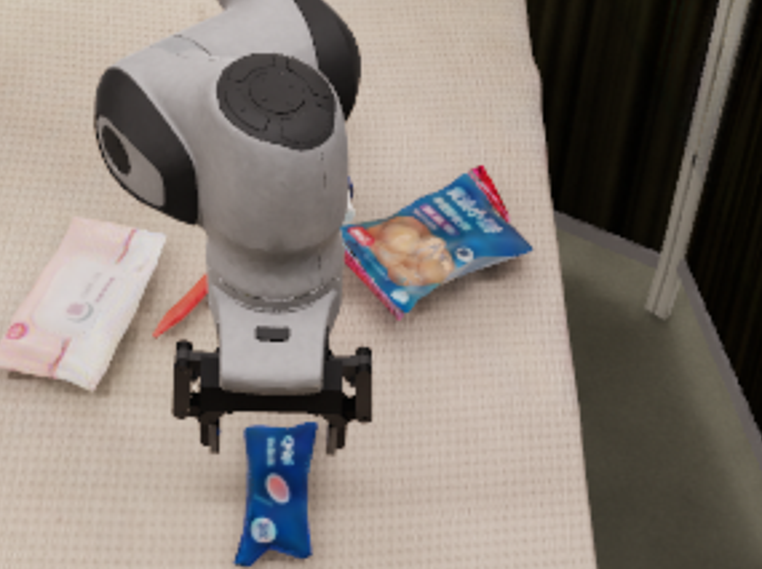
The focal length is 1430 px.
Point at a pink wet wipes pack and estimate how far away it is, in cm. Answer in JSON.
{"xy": [81, 300], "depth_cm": 121.5}
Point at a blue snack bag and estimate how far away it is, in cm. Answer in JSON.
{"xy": [394, 255], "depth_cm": 129.2}
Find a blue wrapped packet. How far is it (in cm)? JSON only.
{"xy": [276, 455], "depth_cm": 116.2}
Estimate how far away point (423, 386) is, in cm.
124.7
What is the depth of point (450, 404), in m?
1.239
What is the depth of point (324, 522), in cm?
115.1
